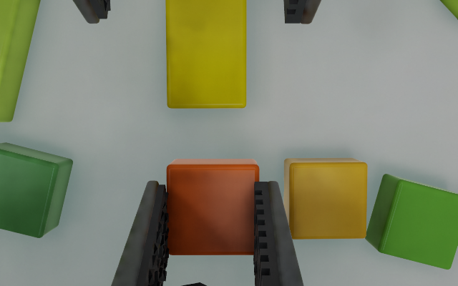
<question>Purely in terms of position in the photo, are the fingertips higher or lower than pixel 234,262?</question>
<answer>higher</answer>
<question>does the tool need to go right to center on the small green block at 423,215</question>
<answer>yep</answer>
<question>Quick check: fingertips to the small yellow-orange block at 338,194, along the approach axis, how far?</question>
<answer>1.6 centimetres</answer>
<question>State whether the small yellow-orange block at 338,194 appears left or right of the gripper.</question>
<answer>right</answer>
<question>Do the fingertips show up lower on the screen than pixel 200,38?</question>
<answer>yep</answer>
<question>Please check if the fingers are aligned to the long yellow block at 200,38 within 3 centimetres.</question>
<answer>nope</answer>
